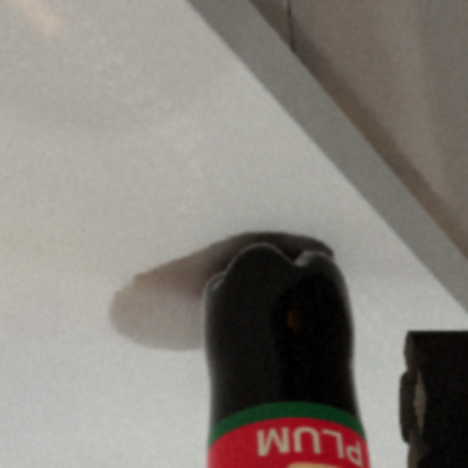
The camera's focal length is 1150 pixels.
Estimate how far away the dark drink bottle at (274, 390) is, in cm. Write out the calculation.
True size: about 5.7 cm
Endpoints: (209, 392), (356, 389)
Size in pixels = sqrt((356 - 209)^2 + (392 - 389)^2) = 147 px
Depth = focal length * true size / size in pixels = 1150 * 5.7 / 147 = 44.6 cm
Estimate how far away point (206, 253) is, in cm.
48.6
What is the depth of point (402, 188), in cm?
51.1
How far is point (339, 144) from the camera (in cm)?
45.8
